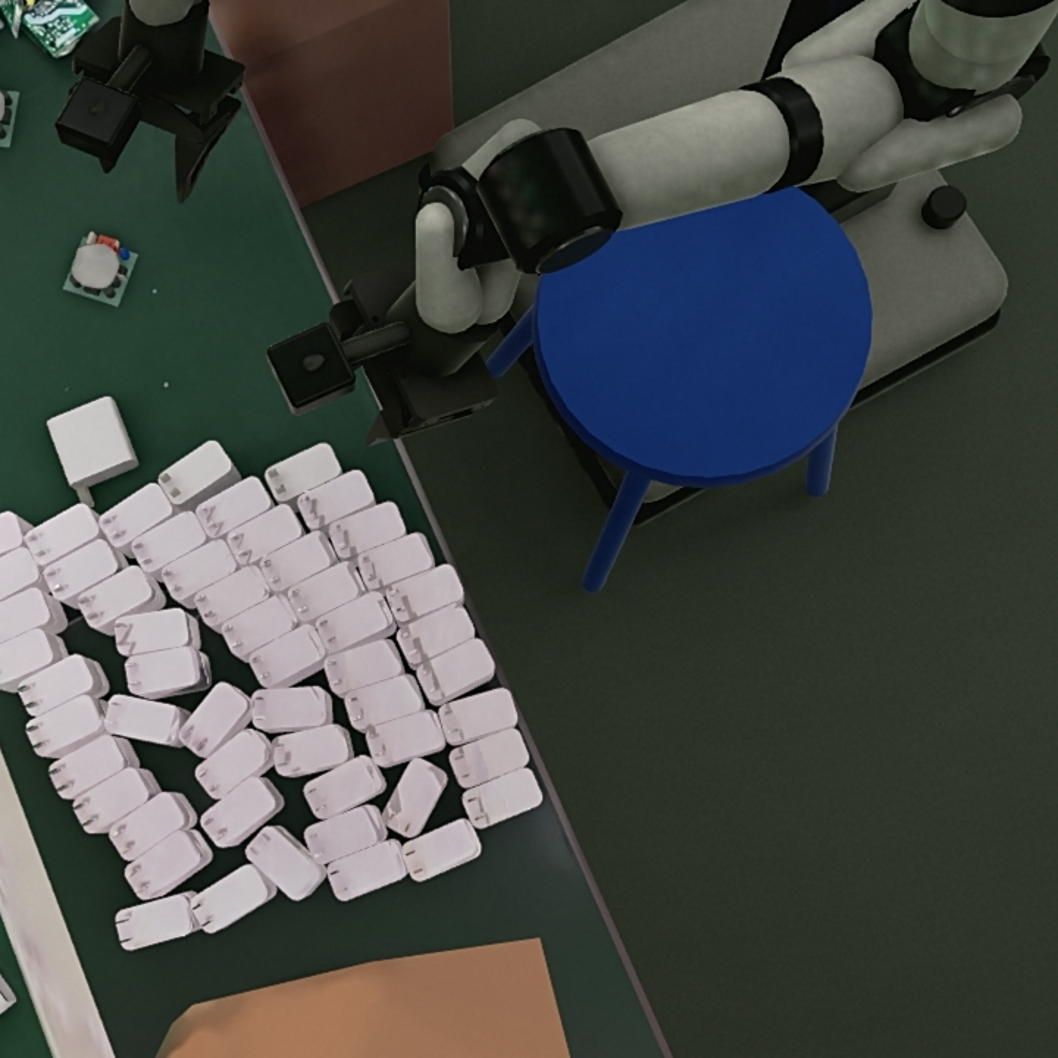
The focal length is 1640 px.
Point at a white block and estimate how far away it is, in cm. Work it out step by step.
Location: (180, 538)
Edge pixels: (140, 565), (202, 528)
Size in pixels = √((202 − 140)² + (565 − 528)²) = 72 px
Physical size ≈ 5.1 cm
Depth = focal length × physical size / size in pixels = 1640 × 5.1 / 72 = 116.2 cm
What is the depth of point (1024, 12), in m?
0.78
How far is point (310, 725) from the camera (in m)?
1.12
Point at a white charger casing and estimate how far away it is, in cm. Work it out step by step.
Location: (316, 465)
Edge pixels: (273, 495), (337, 463)
Size in pixels = √((337 − 273)² + (495 − 463)²) = 72 px
Physical size ≈ 5.0 cm
Depth = focal length × physical size / size in pixels = 1640 × 5.0 / 72 = 113.9 cm
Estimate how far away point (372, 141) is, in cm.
190.2
